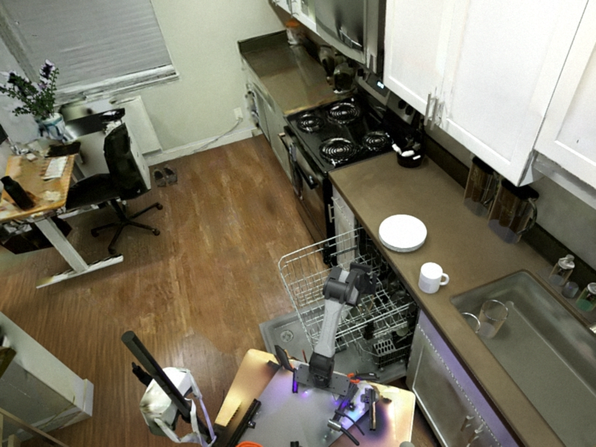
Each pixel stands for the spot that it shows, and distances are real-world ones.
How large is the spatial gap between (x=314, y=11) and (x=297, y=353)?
6.970ft

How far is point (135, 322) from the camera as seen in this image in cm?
264.6

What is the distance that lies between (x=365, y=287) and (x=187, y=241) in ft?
6.469

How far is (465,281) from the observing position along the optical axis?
4.949 ft

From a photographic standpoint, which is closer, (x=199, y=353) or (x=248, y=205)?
(x=199, y=353)

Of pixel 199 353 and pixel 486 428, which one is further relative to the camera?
pixel 199 353

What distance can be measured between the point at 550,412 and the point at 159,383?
53.26 inches

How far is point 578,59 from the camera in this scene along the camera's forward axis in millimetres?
908

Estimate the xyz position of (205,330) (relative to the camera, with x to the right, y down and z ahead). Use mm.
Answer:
(-627, 721, 2536)

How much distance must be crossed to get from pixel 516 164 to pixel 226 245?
2.308 metres

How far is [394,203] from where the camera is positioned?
6.172 feet

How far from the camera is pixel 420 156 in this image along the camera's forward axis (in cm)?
211.3

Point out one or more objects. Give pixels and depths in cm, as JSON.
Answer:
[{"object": "cabinet door", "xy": [423, 372], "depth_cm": 176.2}, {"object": "water pitcher", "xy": [510, 201], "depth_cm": 151.3}, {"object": "dishwasher rack", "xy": [325, 257], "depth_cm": 201.3}, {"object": "white plate", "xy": [414, 233], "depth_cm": 168.2}]

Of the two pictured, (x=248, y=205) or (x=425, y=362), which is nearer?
(x=425, y=362)

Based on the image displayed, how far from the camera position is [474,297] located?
1540 mm

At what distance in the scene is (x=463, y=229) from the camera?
1.709 meters

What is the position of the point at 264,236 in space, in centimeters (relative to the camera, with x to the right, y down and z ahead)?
(-27.7, 10.4, 311.3)

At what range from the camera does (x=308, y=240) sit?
3.024 m
